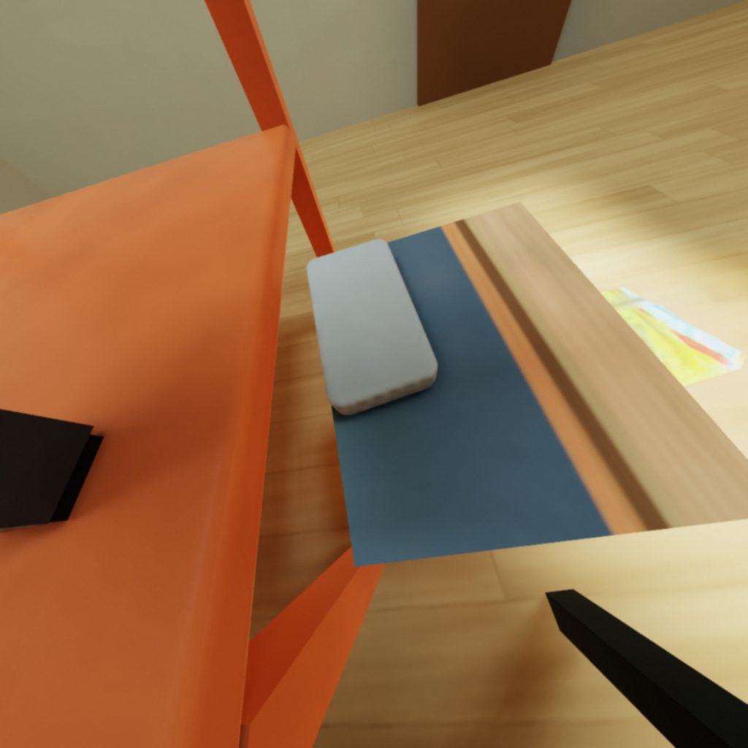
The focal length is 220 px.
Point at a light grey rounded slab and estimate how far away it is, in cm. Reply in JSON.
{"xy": [366, 369], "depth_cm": 11.5}
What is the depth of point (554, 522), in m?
0.089
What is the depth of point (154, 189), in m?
0.284
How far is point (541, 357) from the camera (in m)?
0.120
